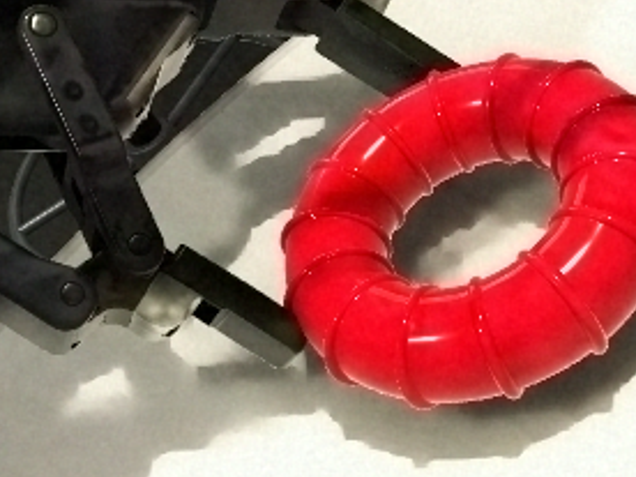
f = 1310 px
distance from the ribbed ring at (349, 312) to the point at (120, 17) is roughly 9.3 cm
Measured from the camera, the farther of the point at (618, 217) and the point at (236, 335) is the point at (236, 335).
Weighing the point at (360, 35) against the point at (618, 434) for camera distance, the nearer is the point at (618, 434).
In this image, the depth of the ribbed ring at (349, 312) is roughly 28.6 cm.
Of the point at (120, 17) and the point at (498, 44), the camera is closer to the point at (120, 17).
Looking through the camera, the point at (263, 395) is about 32.6 cm away.
